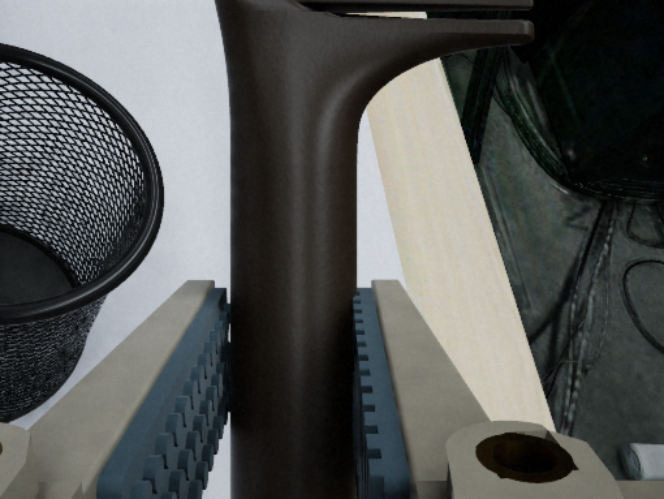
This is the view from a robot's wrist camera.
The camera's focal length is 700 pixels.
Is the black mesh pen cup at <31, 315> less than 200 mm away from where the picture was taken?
yes
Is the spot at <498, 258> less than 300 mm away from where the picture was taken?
no
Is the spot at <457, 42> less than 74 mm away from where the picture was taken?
no
